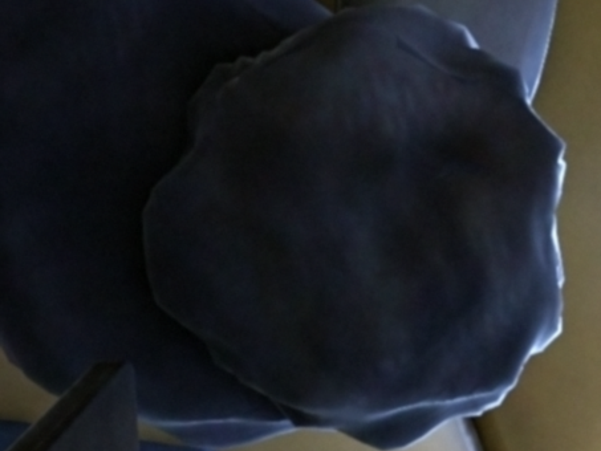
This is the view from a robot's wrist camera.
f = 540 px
Query: how much do we shift the wrist sideways to center the fingers on point 235,370
Measure in cm. Use a full sentence.
Result: The off-center distance of point 235,370 from the gripper centerline is 4.1 cm to the left.
Query: Point 342,403: how do the jaws need to move on all three axes to get there, in cm? Use a full sentence.
Result: The displacement from the fingertips to point 342,403 in the end-effector frame is 0.5 cm to the left, 3.1 cm down and 4.6 cm forward.
Query: What's the end-effector-frame vertical offset between the gripper's line and point 386,12, in cm? Use a full sentence.
Result: In the gripper's frame, point 386,12 sits relative to its pointing line, up or down, at 8.6 cm up.
Query: teleop check: sideways distance from claw to point 386,12, in cm? Use a full sentence.
Result: The arm's lateral step to align the jaws with point 386,12 is 0.9 cm to the right.
Query: How far ahead of the fingertips is point 386,12, measured along the gripper's pointing direction, in cm? Use a full sentence.
Result: To be level with point 386,12, the gripper must still advance 7.5 cm.
Query: How far away along the pointing direction is point 235,370 from the gripper fingertips, in cm? Use a full sentence.
Result: The forward distance from the fingertips along the tool axis to point 235,370 is 6.6 cm.
